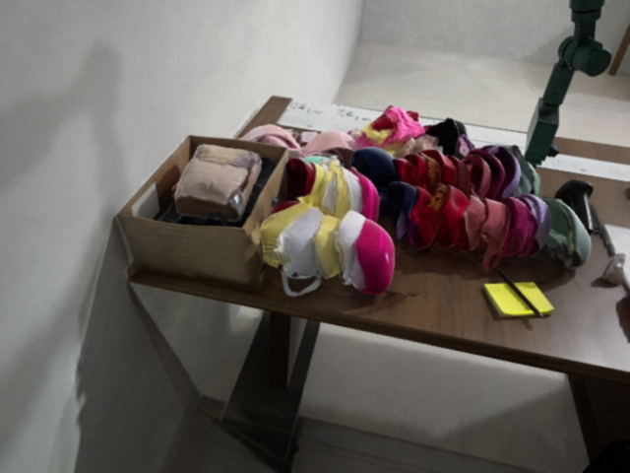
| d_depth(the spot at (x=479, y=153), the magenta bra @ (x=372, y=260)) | 25.7 centimetres. |
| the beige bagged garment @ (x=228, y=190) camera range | 87.8 centimetres. |
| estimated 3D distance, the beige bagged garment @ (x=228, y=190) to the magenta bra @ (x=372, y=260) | 28.1 centimetres. |
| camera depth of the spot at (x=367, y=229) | 86.7 centimetres. |
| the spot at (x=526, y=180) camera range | 113.1 centimetres. |
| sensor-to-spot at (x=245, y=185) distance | 91.4 centimetres. |
